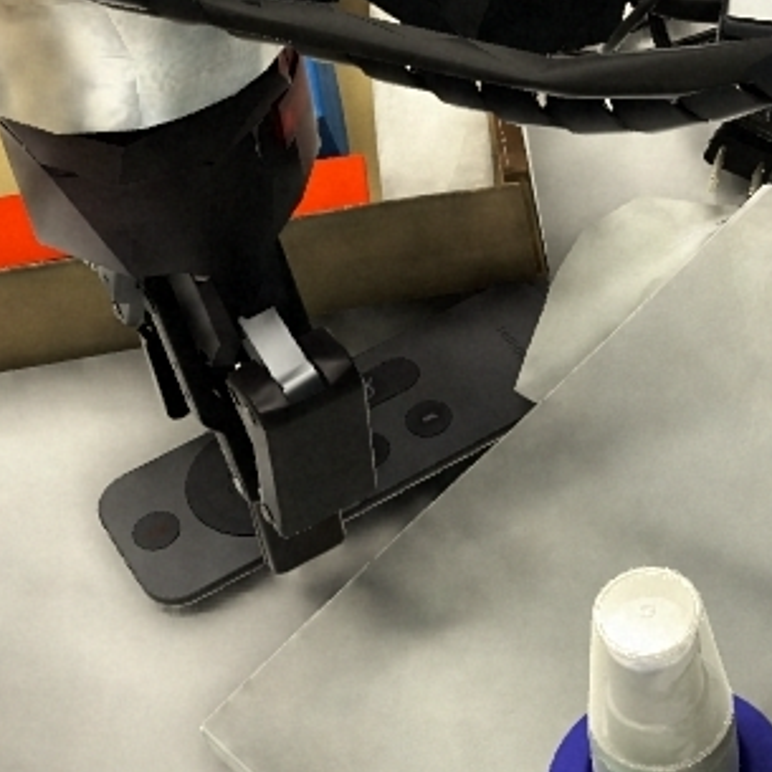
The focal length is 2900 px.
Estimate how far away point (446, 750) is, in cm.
73.6
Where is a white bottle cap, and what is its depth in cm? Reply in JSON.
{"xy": [641, 654], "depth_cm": 53.6}
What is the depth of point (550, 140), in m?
0.907
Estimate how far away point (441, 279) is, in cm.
85.5
